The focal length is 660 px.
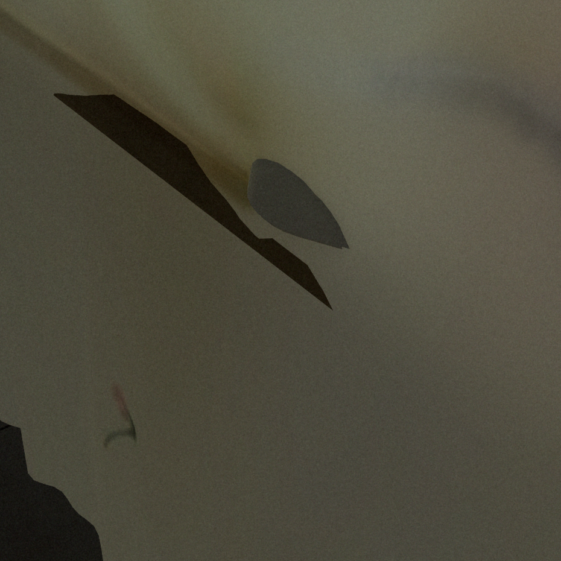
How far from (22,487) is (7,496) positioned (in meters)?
0.023

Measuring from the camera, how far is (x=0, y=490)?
3.123ft

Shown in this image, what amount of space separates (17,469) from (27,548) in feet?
0.428

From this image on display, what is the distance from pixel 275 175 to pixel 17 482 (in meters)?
0.903

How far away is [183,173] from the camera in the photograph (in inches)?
10.91

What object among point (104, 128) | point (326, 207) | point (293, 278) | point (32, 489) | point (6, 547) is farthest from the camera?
point (32, 489)

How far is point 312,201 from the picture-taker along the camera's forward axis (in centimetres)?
21.1

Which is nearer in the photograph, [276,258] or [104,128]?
[276,258]

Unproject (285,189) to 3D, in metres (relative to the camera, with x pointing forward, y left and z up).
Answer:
(0.213, -0.001, 0.029)

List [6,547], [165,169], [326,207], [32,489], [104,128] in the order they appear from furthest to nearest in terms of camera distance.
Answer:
[32,489] > [6,547] > [104,128] > [165,169] > [326,207]

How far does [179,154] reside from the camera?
0.275m

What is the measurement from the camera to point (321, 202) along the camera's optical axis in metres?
0.210

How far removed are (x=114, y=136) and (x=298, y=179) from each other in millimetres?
137

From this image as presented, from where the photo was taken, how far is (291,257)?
9.54 inches

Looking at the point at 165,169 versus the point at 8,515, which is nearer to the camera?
the point at 165,169

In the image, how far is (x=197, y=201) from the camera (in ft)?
0.907

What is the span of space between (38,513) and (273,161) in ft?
2.865

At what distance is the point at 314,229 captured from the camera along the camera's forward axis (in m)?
0.216

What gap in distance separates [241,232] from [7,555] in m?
0.804

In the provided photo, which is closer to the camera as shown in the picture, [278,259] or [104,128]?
[278,259]

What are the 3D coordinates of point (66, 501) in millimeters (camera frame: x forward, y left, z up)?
(951, 305, -315)

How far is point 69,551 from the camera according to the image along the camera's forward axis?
0.895 metres

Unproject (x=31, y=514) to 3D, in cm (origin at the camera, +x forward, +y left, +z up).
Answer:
(92.9, 34.7, -32.5)
